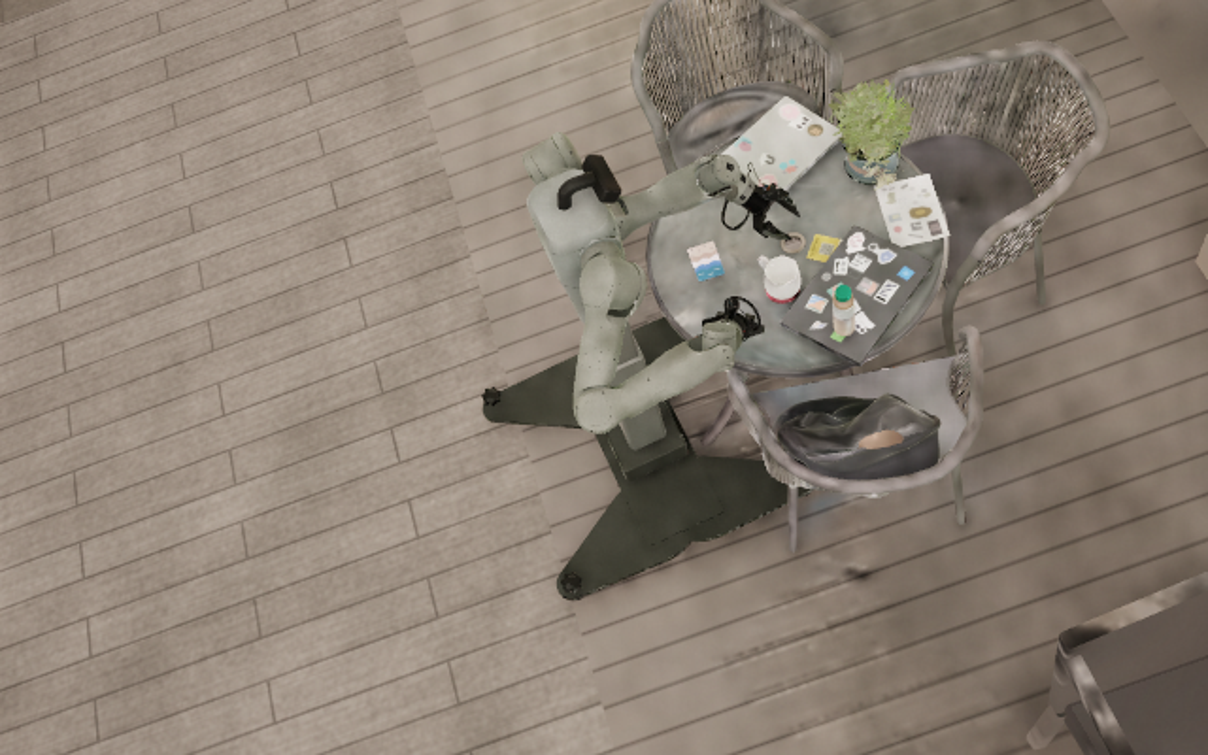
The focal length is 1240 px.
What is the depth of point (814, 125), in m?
3.489
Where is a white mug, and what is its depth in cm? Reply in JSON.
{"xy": [780, 287], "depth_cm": 319.3}
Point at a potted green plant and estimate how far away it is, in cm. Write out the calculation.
Position in the image: (880, 165)
Opposite edges: (863, 83), (892, 182)
Apparent span = √((892 − 863)² + (182 − 83)²) = 103 px
Real span ≈ 27.4 cm
Depth = focal length × real span ÷ apparent span = 1240 × 27.4 ÷ 103 = 329.9 cm
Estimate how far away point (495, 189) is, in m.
4.548
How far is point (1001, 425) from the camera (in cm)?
375.8
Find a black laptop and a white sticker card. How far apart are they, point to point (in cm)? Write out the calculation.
Black laptop: pixel (863, 261), depth ≈ 324.6 cm
White sticker card: pixel (922, 223), depth ≈ 329.7 cm
Difference across the image ≈ 19.7 cm
Depth difference = 329.7 − 324.6 = 5.1 cm
Straight-line distance = √(difference across the image² + depth difference²) = √(19.7² + 5.1²) = 20.3 cm
